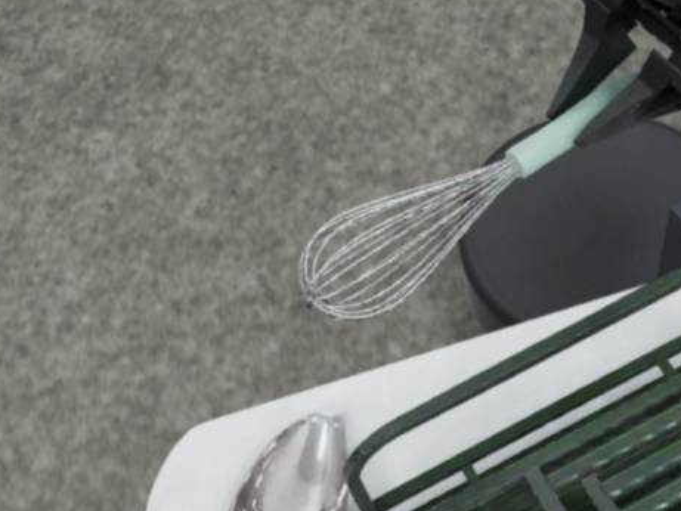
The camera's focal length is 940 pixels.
**Question:** Could you check which is nearer to the camera, the spot at pixel column 105, row 141 or the green handled whisk near column 562, row 141?
**Answer:** The green handled whisk near column 562, row 141

**Question:** How much distance separates the camera from the kitchen storage rack near column 612, row 483 (m)?
**Answer:** 0.5 m

**Question:** depth of the spot at pixel column 285, row 133
I need it in m.
**Answer:** 2.0 m

**Question:** I'd like to know how much farther the spot at pixel column 634, row 36 is than the spot at pixel column 519, row 182 from where the camera is. I need it in m.
**Answer:** 0.4 m

**Question:** depth from camera for the spot at pixel column 71, row 99
I need it in m.
**Answer:** 2.1 m

**Question:** quick q: the spot at pixel column 548, row 210 under 0.9 m from the cam? (Y/N)
**Answer:** N

**Question:** What's the depth to the spot at pixel column 216, row 0 (m)?
**Answer:** 2.2 m

